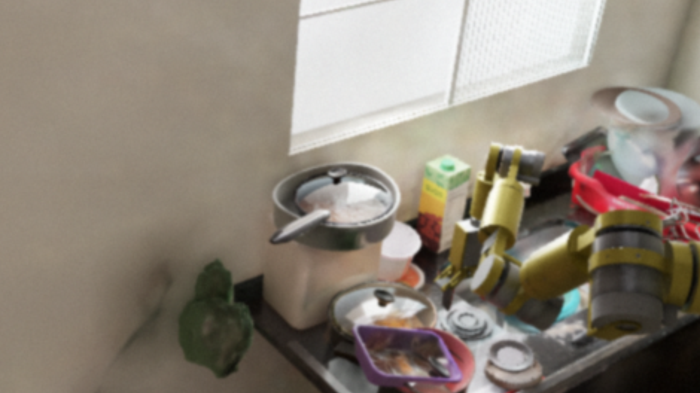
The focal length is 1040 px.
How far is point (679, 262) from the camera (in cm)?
142.4
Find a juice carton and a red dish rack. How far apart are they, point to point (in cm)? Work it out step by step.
Juice carton: pixel (434, 210), depth: about 235.2 cm
Red dish rack: pixel (606, 198), depth: about 249.9 cm
Offset across the image: about 43.2 cm
Depth offset = 249.9 - 235.2 = 14.7 cm
Distance = sqrt(offset across the image^2 + depth offset^2) = sqrt(43.2^2 + 14.7^2) = 45.6 cm
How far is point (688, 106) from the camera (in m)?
2.612
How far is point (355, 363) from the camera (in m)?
2.048
